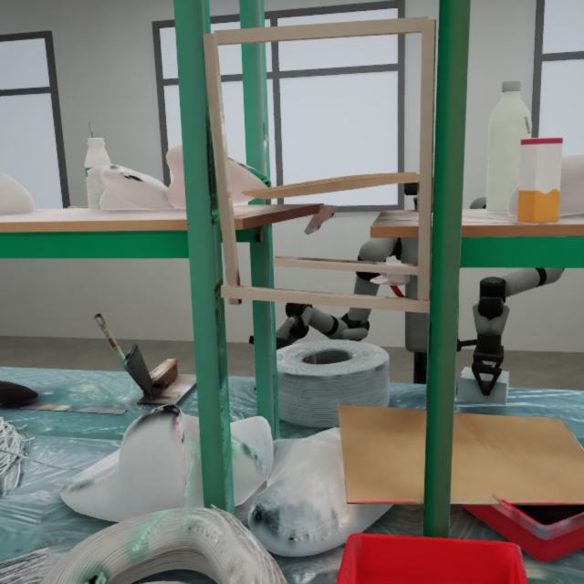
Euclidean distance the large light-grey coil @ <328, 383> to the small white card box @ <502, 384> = 16.5 inches
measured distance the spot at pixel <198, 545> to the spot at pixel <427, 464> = 14.1 inches
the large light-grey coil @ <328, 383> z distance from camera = 56.9 inches
